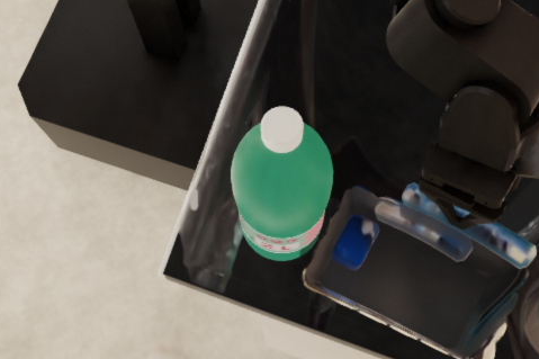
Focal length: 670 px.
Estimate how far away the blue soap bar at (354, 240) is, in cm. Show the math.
Physical span ≈ 5.6 cm
Endpoints: (342, 265), (367, 218)
Span in the image = √((367 - 342)² + (265 - 218)²) = 53 px
Depth = focal length · physical span / span in the image = 670 · 5.6 / 53 = 70.8 cm
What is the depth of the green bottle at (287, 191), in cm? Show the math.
Physical span ≈ 8.1 cm
Endpoints: (232, 191), (330, 191)
Span in the image = 330 - 232 = 98 px
Depth = focal length · physical span / span in the image = 670 · 8.1 / 98 = 55.4 cm
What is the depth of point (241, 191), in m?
0.55
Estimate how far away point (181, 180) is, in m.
1.58
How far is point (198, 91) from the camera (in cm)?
150.3
